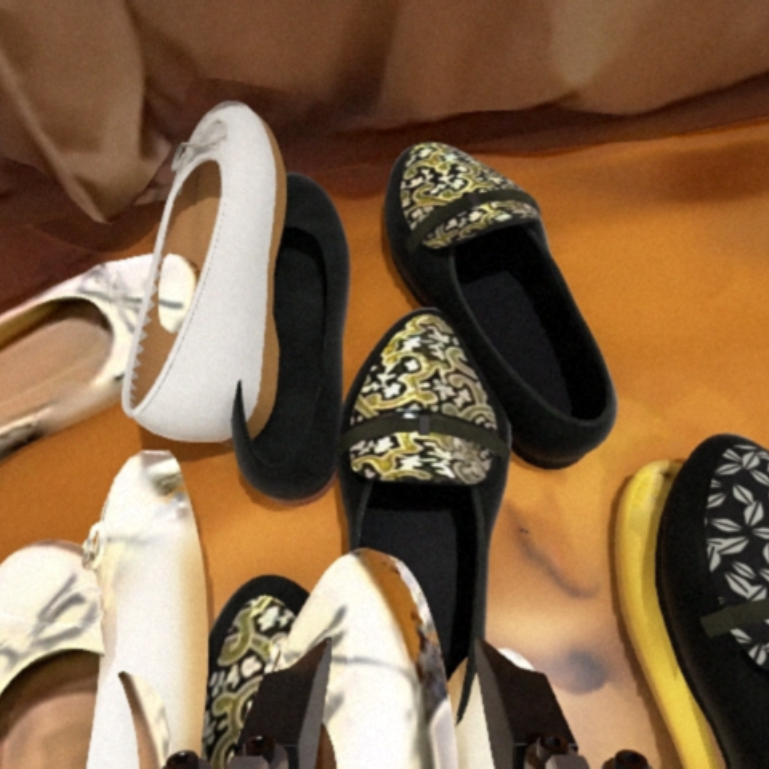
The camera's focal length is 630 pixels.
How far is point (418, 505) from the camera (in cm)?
32.7
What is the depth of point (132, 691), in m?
0.23
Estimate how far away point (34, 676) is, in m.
0.26
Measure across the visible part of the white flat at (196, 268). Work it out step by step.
Actual size ≈ 7.3 cm
Edge pixels: (152, 259), (273, 284)
Apparent size = √((273 - 152)² + (284 - 259)²) = 124 px
